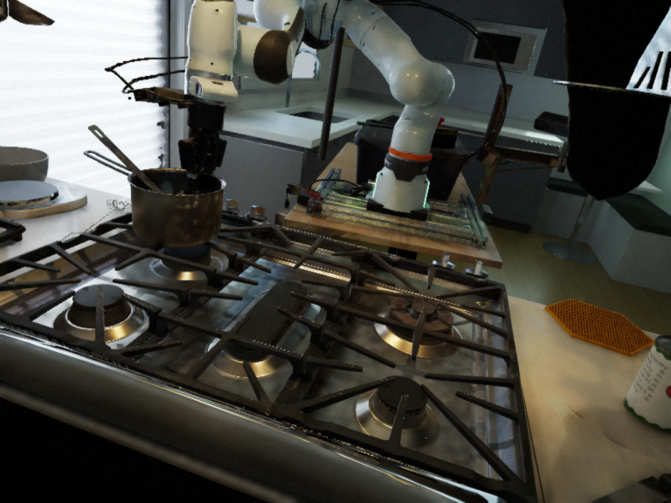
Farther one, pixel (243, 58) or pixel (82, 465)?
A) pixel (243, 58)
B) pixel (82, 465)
A
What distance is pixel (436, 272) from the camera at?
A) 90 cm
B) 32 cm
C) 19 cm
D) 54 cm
A
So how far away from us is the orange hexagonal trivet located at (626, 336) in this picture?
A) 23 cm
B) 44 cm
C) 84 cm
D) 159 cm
C
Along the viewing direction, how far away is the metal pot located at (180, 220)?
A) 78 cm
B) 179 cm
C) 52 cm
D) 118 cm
A
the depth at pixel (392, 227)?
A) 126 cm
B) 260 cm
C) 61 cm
A
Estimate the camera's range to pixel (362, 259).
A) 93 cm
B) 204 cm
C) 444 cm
A
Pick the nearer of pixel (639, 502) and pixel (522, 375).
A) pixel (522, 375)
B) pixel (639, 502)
B
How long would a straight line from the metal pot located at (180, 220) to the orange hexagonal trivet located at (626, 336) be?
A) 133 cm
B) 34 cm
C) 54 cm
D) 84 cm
D
